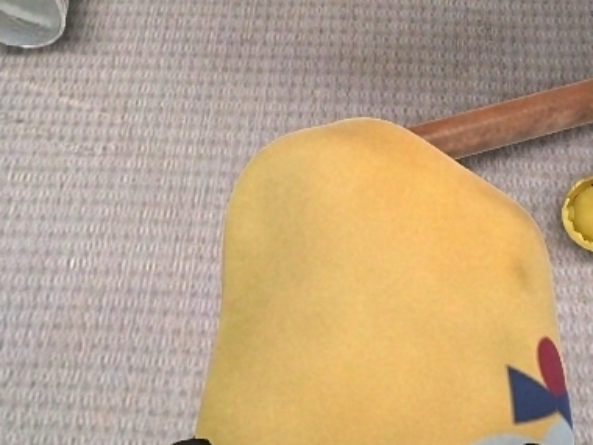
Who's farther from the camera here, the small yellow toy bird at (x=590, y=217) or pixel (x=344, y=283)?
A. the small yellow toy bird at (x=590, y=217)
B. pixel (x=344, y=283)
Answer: A
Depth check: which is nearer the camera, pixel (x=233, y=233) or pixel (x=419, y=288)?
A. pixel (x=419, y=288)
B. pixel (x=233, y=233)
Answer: A
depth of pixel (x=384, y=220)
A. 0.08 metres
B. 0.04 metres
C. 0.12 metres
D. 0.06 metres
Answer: C
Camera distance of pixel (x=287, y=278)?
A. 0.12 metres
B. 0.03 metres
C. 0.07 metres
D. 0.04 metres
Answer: A
